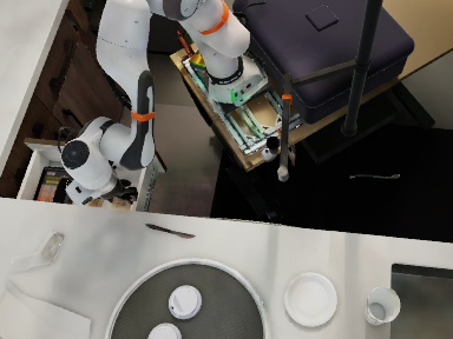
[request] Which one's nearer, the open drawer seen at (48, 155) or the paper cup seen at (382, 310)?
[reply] The paper cup.
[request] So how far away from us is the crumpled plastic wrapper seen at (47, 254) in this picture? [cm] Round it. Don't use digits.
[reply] One hundred thirty-nine centimetres.
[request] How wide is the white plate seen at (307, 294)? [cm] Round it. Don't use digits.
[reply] Fifteen centimetres.
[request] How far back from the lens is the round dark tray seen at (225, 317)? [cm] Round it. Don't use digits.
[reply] One hundred thirty centimetres.
